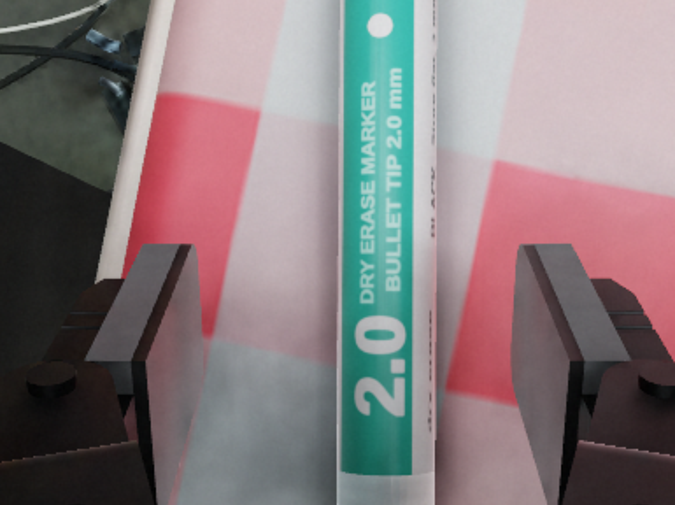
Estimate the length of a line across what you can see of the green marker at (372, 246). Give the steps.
Actual span: about 1.6 cm
Edge pixels: (338, 246), (436, 246)
Span in the image = 436 - 338 = 98 px
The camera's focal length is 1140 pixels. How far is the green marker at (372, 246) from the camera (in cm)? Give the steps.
Depth = focal length * actual span / span in the image = 1140 * 1.6 / 98 = 18.6 cm
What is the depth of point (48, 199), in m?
0.65
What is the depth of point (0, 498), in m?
0.09
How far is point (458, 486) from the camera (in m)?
0.20
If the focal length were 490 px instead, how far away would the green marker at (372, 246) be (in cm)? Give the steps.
Depth = focal length * actual span / span in the image = 490 * 1.6 / 98 = 8.0 cm
